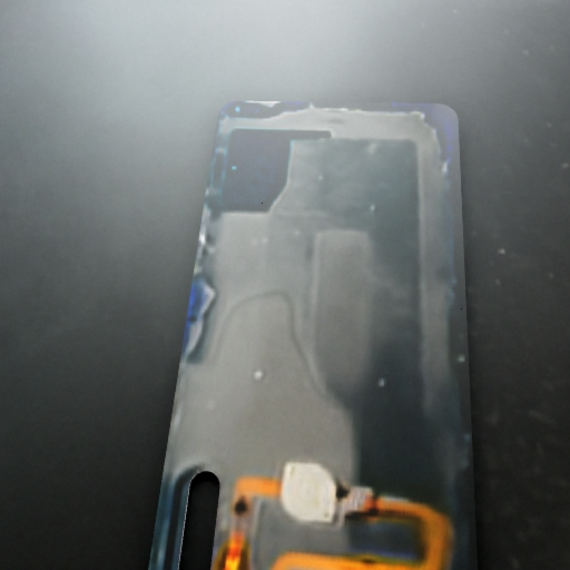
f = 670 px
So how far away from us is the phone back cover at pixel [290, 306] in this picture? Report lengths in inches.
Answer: Approximately 6.8 inches.
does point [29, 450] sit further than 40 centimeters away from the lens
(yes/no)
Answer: No
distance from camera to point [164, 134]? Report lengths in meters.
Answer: Roughly 0.204 meters.
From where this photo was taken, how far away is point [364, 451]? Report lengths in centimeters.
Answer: Depth: 15.4 centimeters.
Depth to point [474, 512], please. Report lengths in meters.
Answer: Depth: 0.146 meters.
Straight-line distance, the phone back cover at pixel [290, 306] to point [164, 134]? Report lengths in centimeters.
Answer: Close to 7.1 centimeters.
